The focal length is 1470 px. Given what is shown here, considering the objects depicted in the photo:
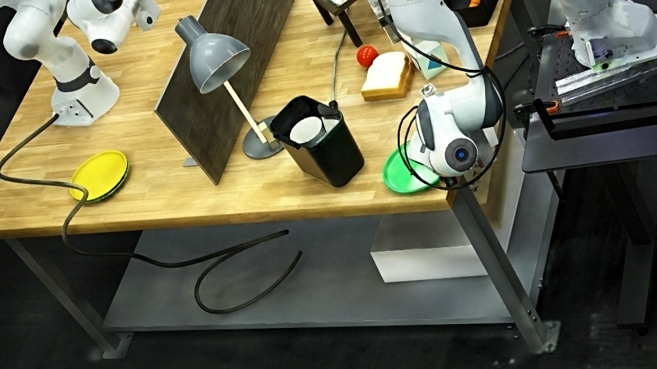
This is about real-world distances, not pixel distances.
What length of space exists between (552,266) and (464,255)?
275 millimetres

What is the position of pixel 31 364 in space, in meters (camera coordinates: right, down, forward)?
(-0.962, 0.584, 4.742)

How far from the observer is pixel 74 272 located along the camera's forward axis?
16.270 feet

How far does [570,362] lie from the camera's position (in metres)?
3.832

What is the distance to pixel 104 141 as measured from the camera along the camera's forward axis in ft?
13.483

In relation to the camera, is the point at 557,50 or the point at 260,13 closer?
the point at 557,50

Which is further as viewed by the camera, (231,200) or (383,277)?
(383,277)

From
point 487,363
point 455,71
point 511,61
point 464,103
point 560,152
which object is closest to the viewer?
point 464,103

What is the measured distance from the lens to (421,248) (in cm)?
400.8

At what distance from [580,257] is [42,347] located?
1.809 meters

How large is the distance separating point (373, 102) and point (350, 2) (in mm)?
282

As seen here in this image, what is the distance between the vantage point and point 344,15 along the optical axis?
382.5cm

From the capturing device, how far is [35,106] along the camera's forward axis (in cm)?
438.2

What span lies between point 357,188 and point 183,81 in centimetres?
53.5

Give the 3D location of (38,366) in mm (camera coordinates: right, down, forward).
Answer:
(-932, 587, 4720)

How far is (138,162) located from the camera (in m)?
3.979

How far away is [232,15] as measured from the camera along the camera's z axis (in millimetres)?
3902
